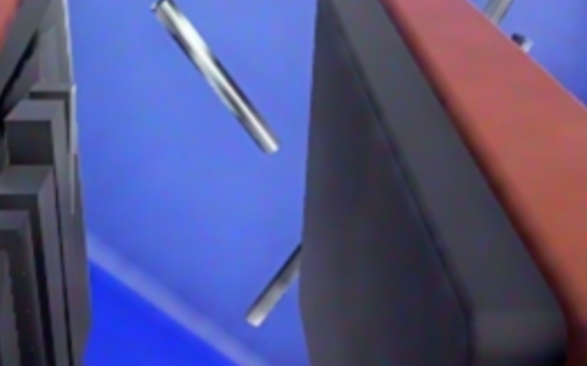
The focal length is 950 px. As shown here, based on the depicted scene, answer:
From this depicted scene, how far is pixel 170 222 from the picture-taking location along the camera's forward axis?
0.394 ft

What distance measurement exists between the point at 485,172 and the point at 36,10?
28mm

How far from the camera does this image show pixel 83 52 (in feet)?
0.353

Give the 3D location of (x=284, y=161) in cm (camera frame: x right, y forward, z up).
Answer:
(-0.1, 11.8, 0.3)

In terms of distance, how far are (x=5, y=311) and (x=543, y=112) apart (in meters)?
0.024

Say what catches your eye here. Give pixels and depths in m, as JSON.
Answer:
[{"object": "silver cylinder", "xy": [201, 61], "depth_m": 0.107}]

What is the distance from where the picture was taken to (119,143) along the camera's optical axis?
4.48 inches

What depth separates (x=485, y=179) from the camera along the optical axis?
3.8 cm

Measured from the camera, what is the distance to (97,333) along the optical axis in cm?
11.4

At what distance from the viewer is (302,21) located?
0.109 m

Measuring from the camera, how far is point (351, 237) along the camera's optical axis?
0.050 metres

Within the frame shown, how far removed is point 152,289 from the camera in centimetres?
12.4

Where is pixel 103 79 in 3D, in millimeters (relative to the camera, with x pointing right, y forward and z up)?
(-22, 109, 12)
